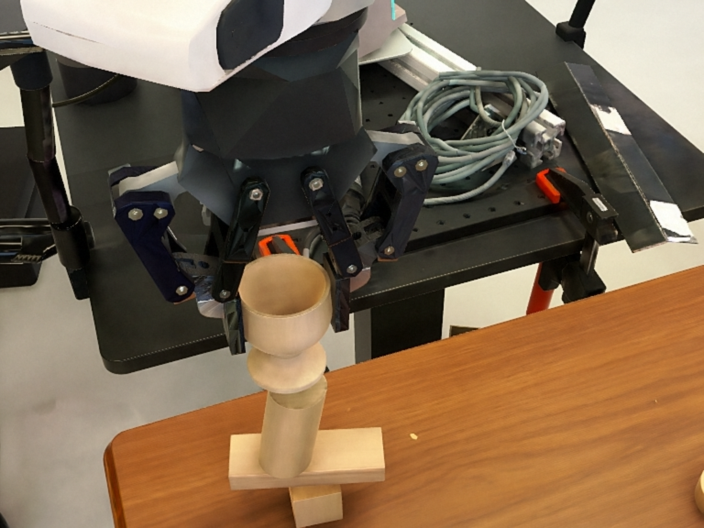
Which of pixel <617, 366> and the long wooden plank block at <362, 460> is the camera farther from?
Pixel <617, 366>.
How far off is the long dark angled strip at <640, 185> from pixel <203, 7>?
63.0 centimeters.
please estimate depth for the long dark angled strip at <640, 185>
78.2 centimeters.
Between pixel <423, 210> and the wooden cup at <282, 342>, which is further from where the shot was taken?
Pixel <423, 210>.
